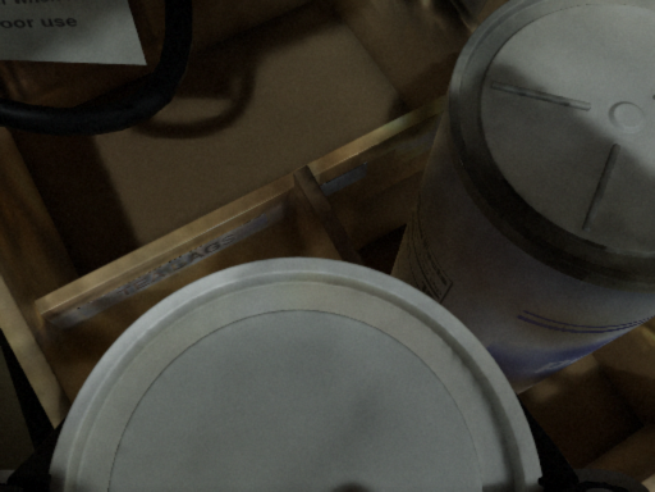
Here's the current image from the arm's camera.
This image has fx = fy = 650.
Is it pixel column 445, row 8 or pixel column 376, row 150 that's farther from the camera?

pixel column 445, row 8

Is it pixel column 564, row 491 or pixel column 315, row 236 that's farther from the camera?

pixel column 315, row 236

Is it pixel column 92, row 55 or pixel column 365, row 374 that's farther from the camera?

pixel column 92, row 55

